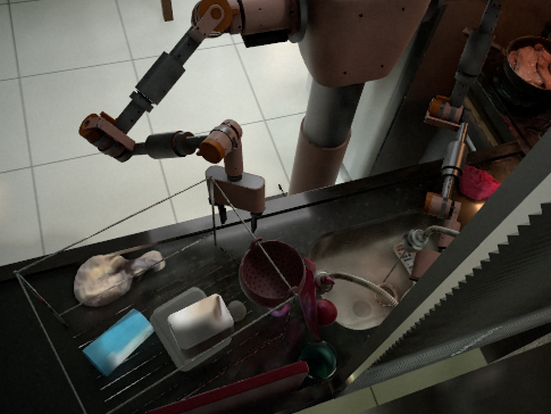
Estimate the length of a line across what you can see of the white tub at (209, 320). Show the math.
Physical size ≈ 13.1 cm
Edges: (174, 339), (229, 312)
Size in pixels = sqrt((229 - 174)^2 + (339 - 312)^2) = 61 px
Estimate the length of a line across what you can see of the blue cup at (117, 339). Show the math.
Physical size ≈ 7.6 cm
Edges: (108, 329), (130, 353)
Size in pixels = sqrt((130 - 108)^2 + (353 - 329)^2) = 33 px
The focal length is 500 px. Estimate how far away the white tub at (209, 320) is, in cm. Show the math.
Distance from the camera = focal length * physical size / size in pixels = 500 * 13.1 / 61 = 107.4 cm
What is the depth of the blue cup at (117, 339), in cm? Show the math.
Distance from the camera = focal length * physical size / size in pixels = 500 * 7.6 / 33 = 115.2 cm
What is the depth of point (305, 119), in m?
1.674
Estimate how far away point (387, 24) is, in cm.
122.6
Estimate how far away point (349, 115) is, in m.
1.564
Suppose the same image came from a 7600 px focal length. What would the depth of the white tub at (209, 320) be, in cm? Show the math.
Distance from the camera = focal length * physical size / size in pixels = 7600 * 13.1 / 61 = 1632.1 cm
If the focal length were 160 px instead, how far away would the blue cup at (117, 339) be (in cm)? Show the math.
Distance from the camera = focal length * physical size / size in pixels = 160 * 7.6 / 33 = 36.8 cm
